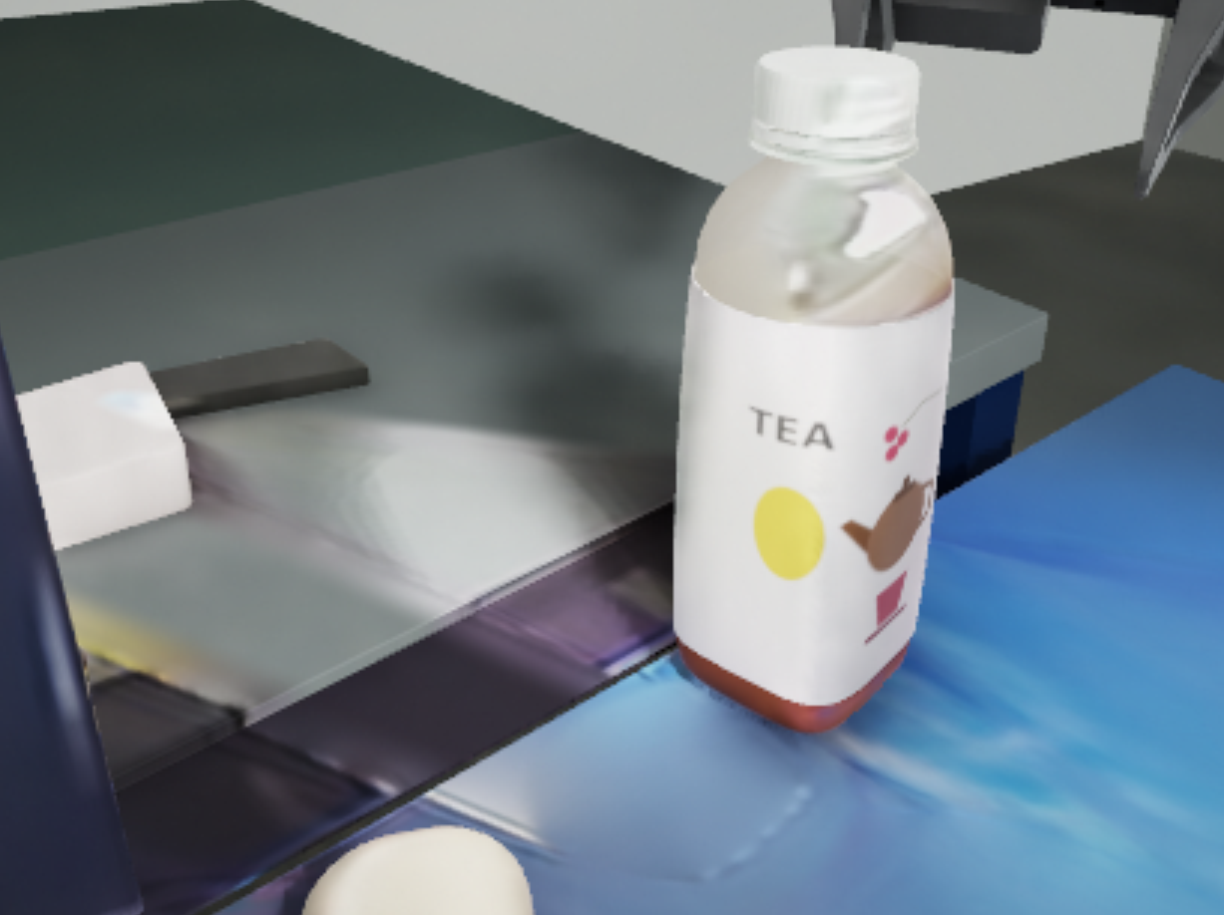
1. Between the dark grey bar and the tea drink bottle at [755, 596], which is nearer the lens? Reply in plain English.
Weighing the tea drink bottle at [755, 596] against the dark grey bar for camera distance, the nearer is the tea drink bottle.
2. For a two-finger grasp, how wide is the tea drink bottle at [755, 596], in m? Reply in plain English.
To fit around the tea drink bottle at [755, 596], the fingers should spread 0.068 m.
